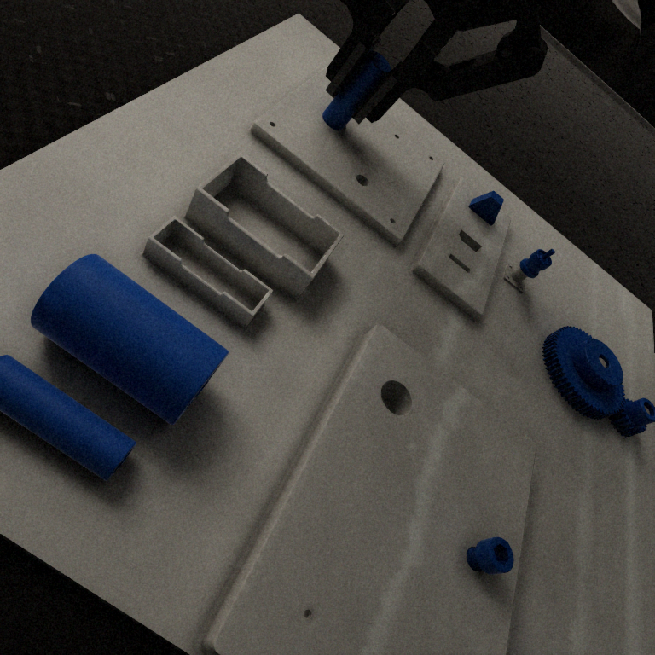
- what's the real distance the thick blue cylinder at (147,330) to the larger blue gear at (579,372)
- Roughly 263 mm
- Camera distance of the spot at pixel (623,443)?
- Roughly 315 mm
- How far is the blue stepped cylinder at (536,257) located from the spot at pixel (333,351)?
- Roughly 170 mm
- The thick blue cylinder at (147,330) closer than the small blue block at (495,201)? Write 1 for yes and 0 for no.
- 1
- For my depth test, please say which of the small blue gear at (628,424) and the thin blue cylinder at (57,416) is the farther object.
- The small blue gear
